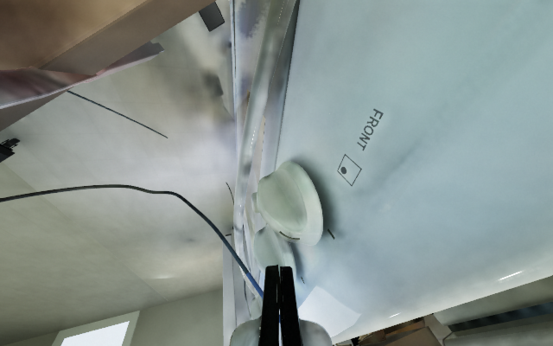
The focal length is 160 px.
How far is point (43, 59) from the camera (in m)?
0.069
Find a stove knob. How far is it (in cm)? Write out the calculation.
Pixel: (290, 190)
Edges: (269, 174), (317, 241)
Apparent size = sqrt((317 - 269)^2 + (241 - 174)^2) = 82 px
Real size ≈ 5.4 cm
Depth = focal length * real size / apparent size = 160 * 5.4 / 82 = 10.5 cm
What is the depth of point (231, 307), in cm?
108.7
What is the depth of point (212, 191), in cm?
121.0
